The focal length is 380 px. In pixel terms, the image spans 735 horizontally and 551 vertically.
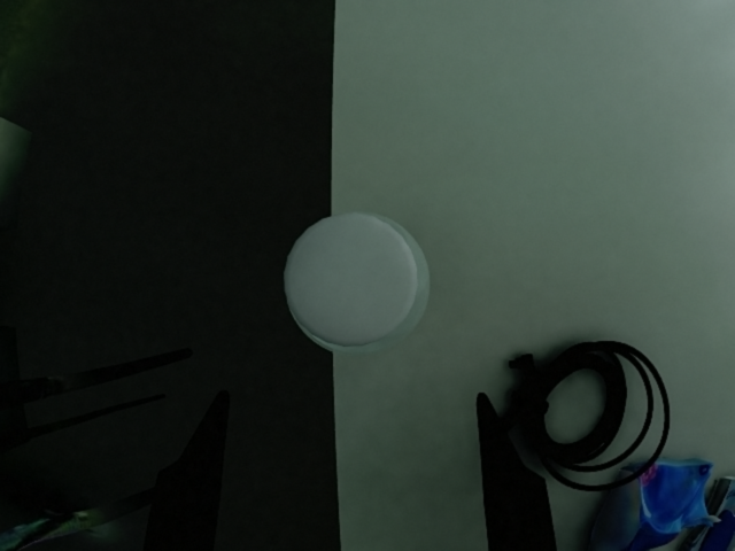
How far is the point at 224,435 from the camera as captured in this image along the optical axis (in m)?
0.109

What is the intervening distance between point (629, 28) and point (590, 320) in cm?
31.8

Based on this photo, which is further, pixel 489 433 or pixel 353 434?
pixel 353 434

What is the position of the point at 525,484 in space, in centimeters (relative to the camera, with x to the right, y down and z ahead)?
(4.2, 5.6, 8.4)

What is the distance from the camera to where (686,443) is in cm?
25.3

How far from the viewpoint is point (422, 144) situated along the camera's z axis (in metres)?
0.264

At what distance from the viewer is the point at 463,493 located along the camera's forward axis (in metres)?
0.254

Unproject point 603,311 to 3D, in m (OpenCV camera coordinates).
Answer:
(0.189, 0.029, 0.259)

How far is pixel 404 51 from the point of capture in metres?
0.267

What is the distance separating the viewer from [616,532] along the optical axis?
22.0 centimetres

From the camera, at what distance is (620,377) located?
0.241 meters

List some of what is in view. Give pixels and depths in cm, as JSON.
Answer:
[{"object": "coiled cable", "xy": [569, 363], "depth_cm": 24.5}]

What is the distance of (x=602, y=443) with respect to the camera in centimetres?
24.6

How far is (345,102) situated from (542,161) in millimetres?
160

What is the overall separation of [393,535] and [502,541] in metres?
0.223

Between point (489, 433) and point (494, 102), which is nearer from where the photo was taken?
point (489, 433)

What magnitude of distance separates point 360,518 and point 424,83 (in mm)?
346
